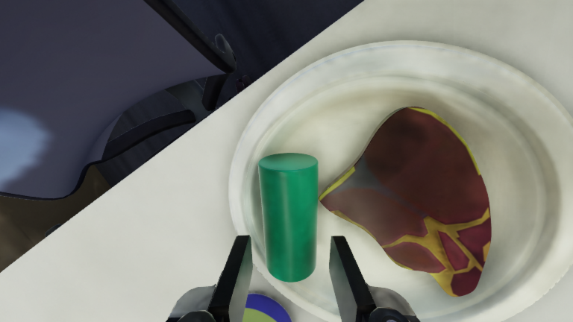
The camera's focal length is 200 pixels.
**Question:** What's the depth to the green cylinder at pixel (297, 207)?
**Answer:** 3.4 inches

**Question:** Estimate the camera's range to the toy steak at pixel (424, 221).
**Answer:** 3.6 inches

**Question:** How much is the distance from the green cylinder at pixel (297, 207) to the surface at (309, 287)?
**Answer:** 2.7 inches

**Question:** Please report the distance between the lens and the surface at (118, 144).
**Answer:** 21.0 inches

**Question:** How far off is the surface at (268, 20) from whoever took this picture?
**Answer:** 30.7 inches

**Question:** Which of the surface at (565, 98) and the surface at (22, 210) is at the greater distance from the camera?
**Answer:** the surface at (22, 210)

